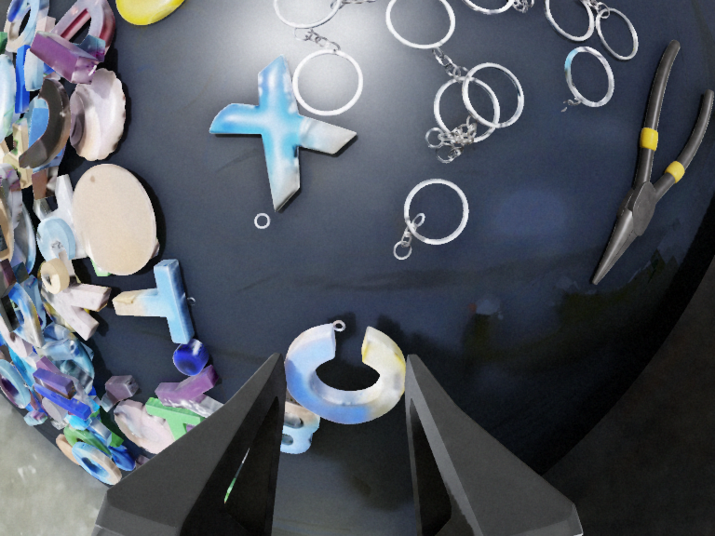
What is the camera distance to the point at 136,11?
100 mm

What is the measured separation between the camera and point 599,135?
0.399 ft

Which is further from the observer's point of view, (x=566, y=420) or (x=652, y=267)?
(x=566, y=420)

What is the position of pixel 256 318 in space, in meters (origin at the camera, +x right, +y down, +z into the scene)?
(-0.049, 0.025, 0.159)

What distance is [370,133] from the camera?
127 mm

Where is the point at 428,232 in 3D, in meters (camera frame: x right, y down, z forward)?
(0.031, -0.015, 0.141)

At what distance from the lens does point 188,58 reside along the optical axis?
0.115m

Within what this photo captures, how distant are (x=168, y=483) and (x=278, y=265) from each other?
109mm

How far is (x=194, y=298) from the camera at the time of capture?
15.6 cm

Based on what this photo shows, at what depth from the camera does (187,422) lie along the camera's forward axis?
0.585ft

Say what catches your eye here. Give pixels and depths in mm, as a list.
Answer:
- blue round gem (183,356): 153 mm
- pliers (638,205): 122 mm

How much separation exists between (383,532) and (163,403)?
22.1 centimetres

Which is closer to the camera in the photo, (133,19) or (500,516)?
(500,516)

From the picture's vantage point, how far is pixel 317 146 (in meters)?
0.123

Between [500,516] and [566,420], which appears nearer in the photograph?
[500,516]

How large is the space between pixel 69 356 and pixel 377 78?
0.228m

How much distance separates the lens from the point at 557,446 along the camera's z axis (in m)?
0.194

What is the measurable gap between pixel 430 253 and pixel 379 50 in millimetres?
89
